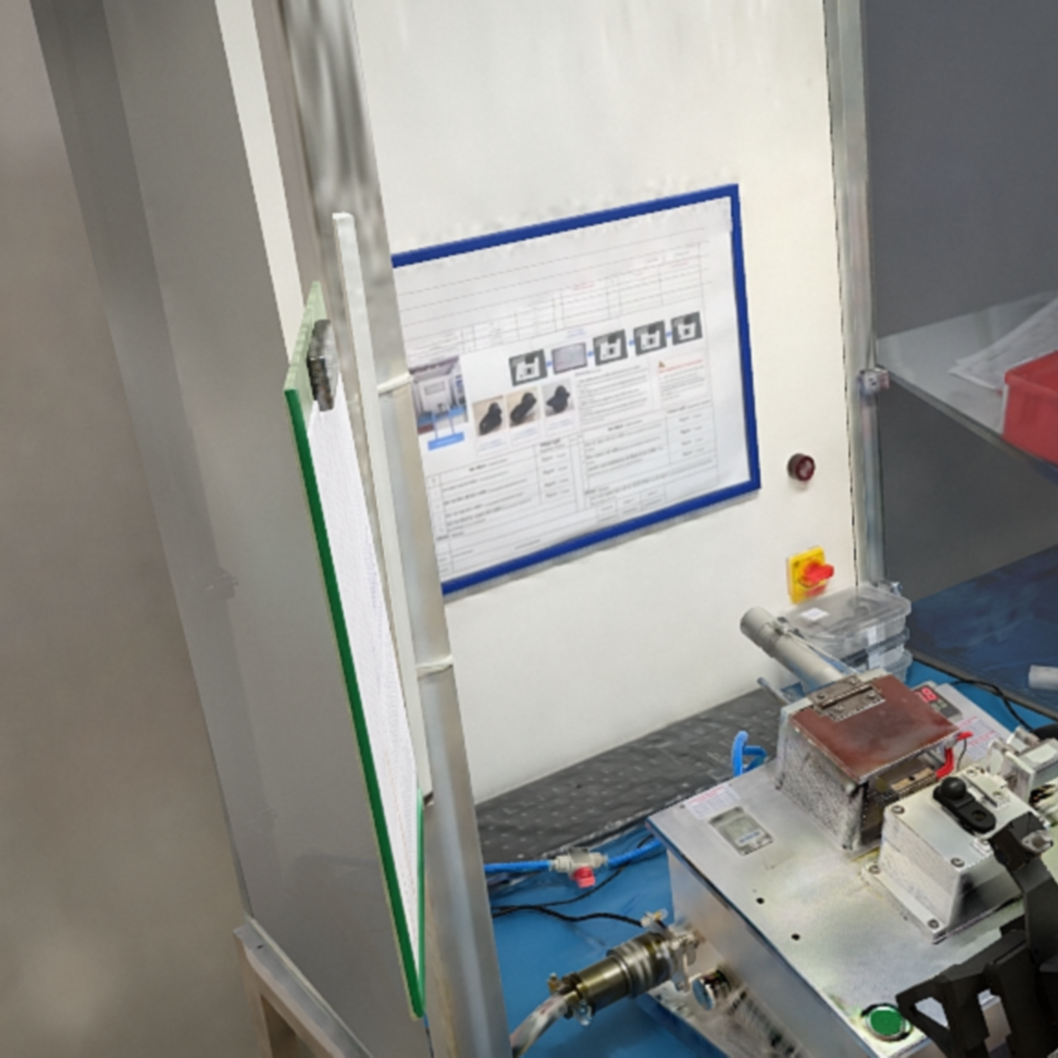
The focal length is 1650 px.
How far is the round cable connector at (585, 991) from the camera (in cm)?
129.5
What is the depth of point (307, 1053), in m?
1.577
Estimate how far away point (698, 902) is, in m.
1.304
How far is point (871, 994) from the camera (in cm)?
117.0
